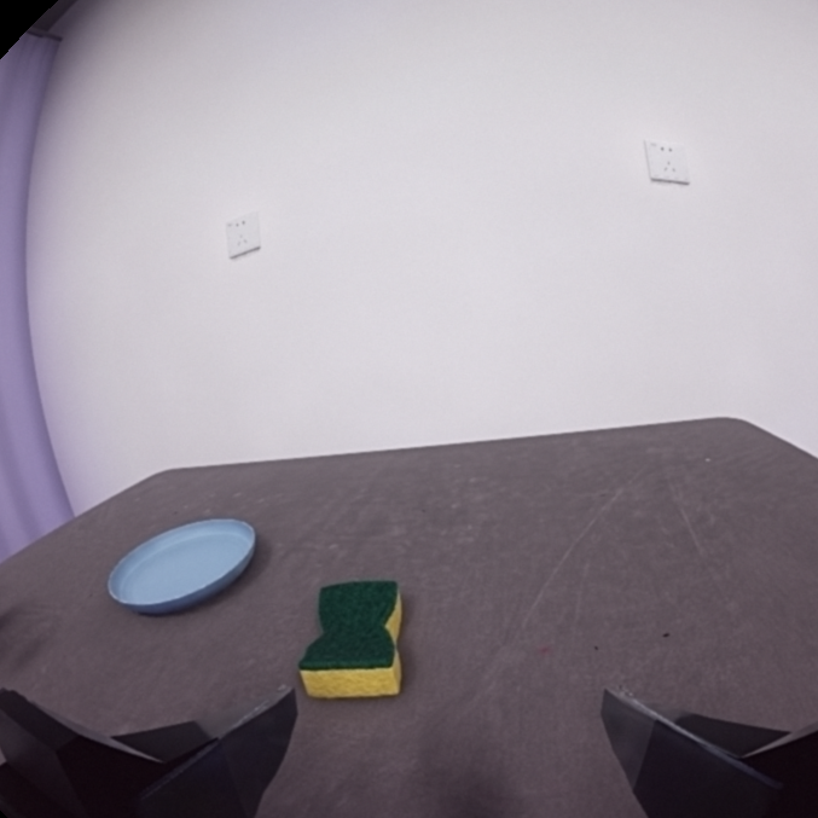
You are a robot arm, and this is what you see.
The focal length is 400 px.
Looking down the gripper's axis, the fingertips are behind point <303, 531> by 38 centimetres.
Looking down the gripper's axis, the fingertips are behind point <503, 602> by 21 centimetres.
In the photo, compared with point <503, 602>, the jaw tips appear lower.
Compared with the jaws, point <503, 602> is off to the right.
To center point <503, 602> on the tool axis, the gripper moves 5 centimetres right and 4 centimetres down.
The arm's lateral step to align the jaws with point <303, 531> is 18 centimetres left.
